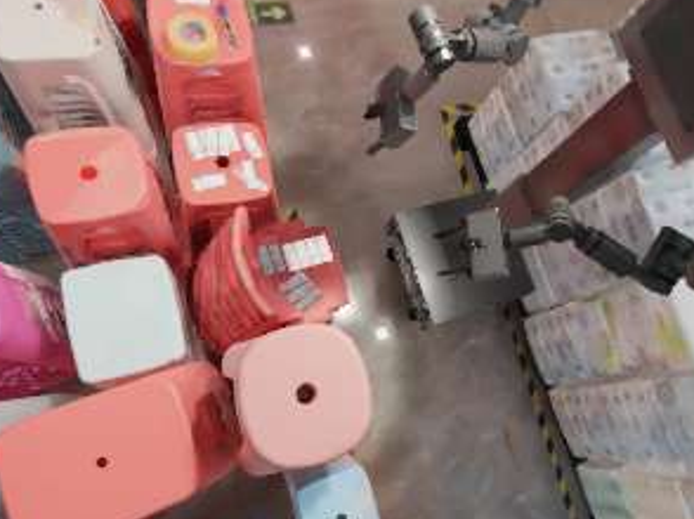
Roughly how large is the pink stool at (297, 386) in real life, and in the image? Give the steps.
Real size ≈ 25.9 cm
Opposite edges: (286, 328), (312, 466)
Size in pixels = √((312 − 286)² + (466 − 328)²) = 140 px
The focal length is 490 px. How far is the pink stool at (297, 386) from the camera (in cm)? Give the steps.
Depth = focal length × real size ÷ size in pixels = 490 × 25.9 ÷ 140 = 90.7 cm
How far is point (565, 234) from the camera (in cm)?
113.7
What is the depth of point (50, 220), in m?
1.314
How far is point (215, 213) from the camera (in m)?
1.592
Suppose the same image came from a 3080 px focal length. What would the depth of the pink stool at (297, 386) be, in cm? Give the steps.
Depth = focal length × real size ÷ size in pixels = 3080 × 25.9 ÷ 140 = 569.8 cm
